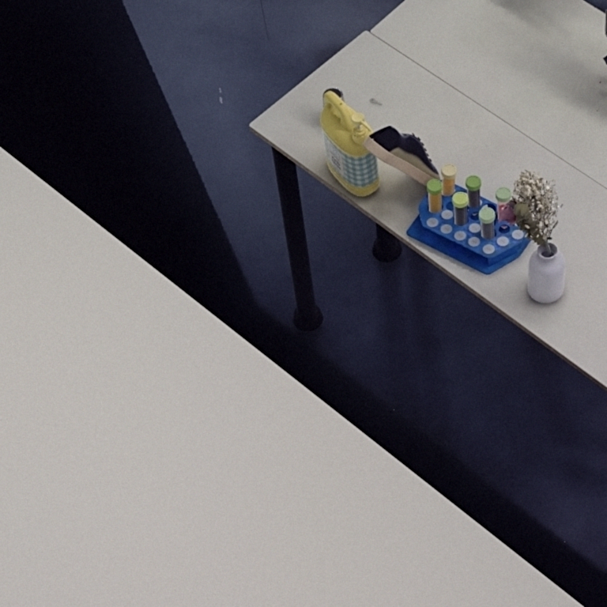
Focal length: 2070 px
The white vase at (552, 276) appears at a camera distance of 14.1 feet.
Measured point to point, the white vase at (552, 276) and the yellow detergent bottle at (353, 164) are 1.7 feet apart.
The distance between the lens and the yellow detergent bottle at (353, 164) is 14.8 feet.
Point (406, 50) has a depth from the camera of 15.9 feet.
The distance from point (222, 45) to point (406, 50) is 3.9 feet.
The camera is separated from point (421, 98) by 15.6 feet.
